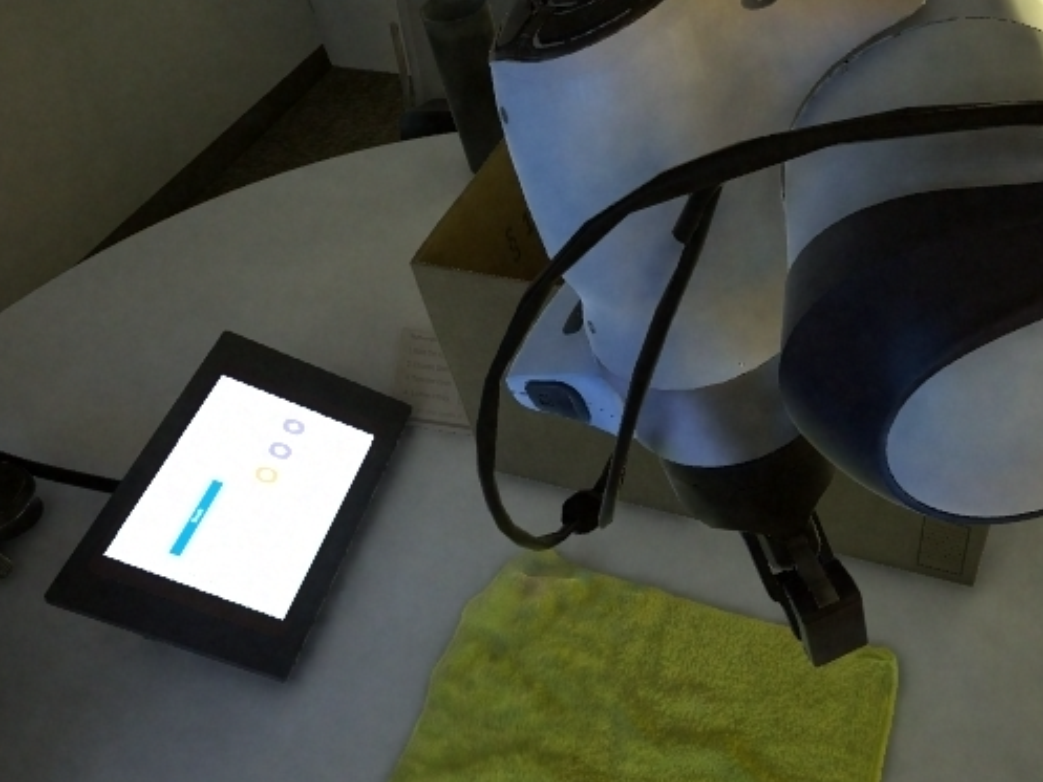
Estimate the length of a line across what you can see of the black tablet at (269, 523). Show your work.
Actual size: about 19.7 cm
Endpoints: (136, 461), (343, 557)
Apparent size = sqrt((343 - 136)^2 + (557 - 461)^2) = 228 px
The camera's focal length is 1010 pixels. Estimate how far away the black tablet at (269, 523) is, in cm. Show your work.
Distance from the camera = focal length * actual size / apparent size = 1010 * 19.7 / 228 = 87.3 cm
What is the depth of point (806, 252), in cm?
25.1
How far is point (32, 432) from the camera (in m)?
1.082
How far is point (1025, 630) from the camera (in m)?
0.792
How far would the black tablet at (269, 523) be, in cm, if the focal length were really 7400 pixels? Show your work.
Distance from the camera = focal length * actual size / apparent size = 7400 * 19.7 / 228 = 639.4 cm
